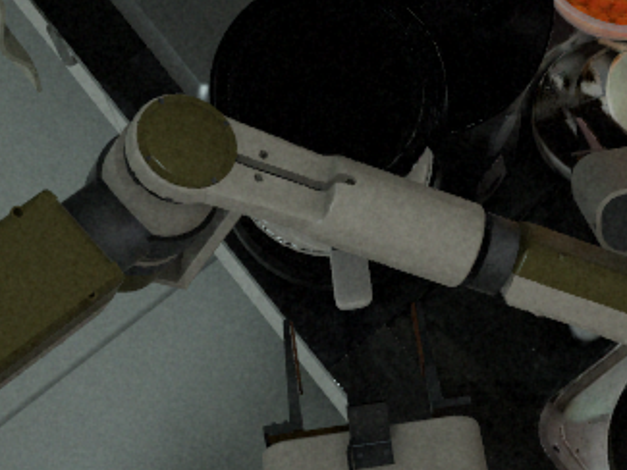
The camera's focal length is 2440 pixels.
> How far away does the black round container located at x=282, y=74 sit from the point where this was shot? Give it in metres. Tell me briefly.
1.68m, roughly.
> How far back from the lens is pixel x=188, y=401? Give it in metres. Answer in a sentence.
The depth is 2.80m.
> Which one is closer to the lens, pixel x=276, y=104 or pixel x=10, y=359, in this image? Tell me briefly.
Pixel x=10, y=359, I think.
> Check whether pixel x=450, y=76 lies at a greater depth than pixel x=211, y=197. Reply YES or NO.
YES
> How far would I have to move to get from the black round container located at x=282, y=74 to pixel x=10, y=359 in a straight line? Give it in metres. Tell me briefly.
roughly 0.39m
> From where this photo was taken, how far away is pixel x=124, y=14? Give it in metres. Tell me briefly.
Close to 1.93m.
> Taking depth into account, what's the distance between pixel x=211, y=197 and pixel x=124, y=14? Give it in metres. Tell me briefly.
About 0.54m apart.
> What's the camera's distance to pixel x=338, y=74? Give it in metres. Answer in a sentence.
Its depth is about 1.70m.
